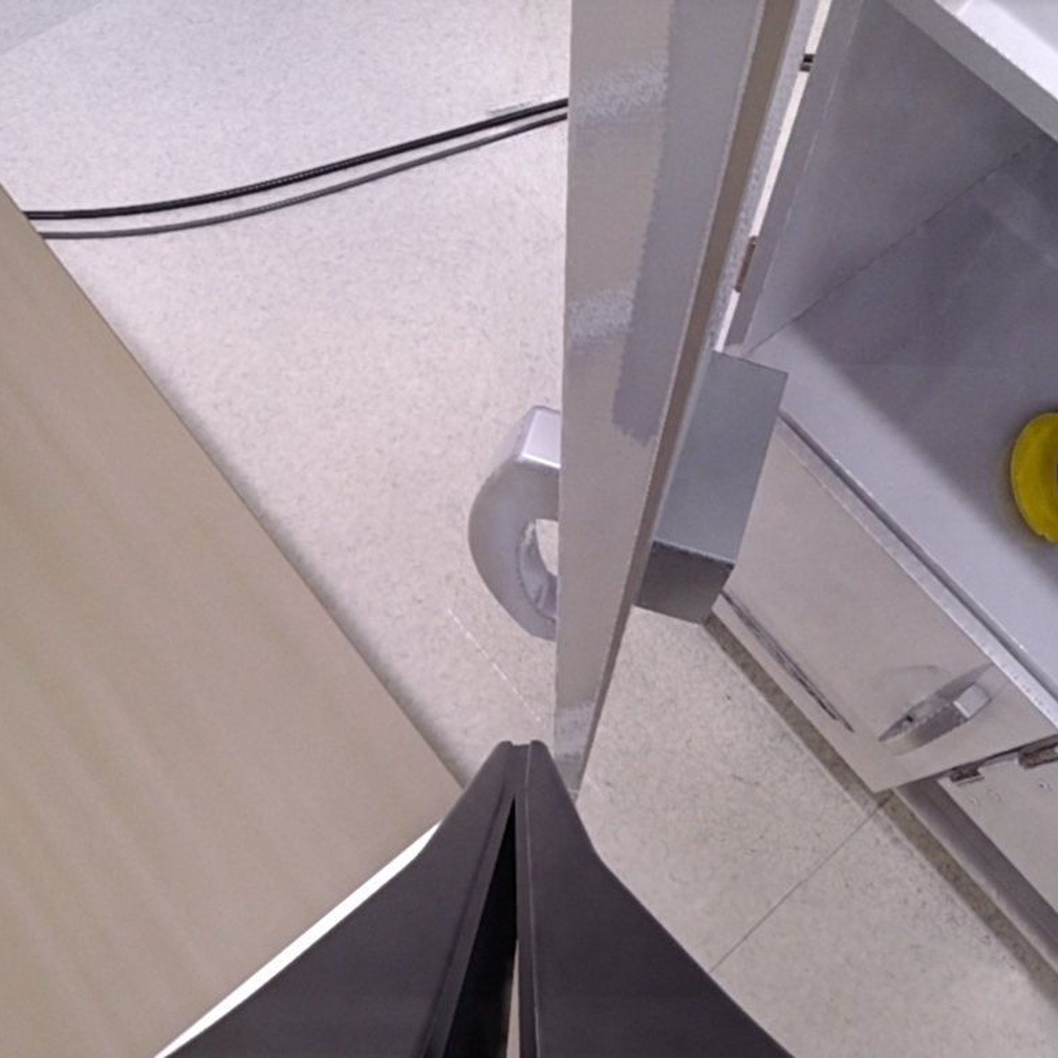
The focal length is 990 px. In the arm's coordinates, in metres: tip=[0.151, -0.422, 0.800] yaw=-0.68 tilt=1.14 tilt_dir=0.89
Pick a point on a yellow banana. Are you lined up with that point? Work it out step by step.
Yellow banana: at (1032, 486)
Spot straight below the gripper: (545, 877)
Offset right in the picture ≈ 0.228 m
Offset up in the picture ≈ 0.164 m
Picture right, in the arm's axes = (cos(yaw), sin(yaw)) = (cos(-0.68), sin(-0.68)) = (0.778, -0.629)
Picture up, in the arm's axes = (-sin(yaw), cos(yaw)) = (0.629, 0.778)
Move = offset right × picture right + offset up × picture up = 0.228 × (0.778, -0.629) + 0.164 × (0.629, 0.778) = (0.281, -0.016) m
Goal = tip + move = (0.151, -0.422) + (0.281, -0.016) = (0.432, -0.438) m
Length of the move = √(0.281² + (-0.016)²) = 0.281 m
Lined up (within 0.02 m)? 0.281 ≥ 0.02, so no
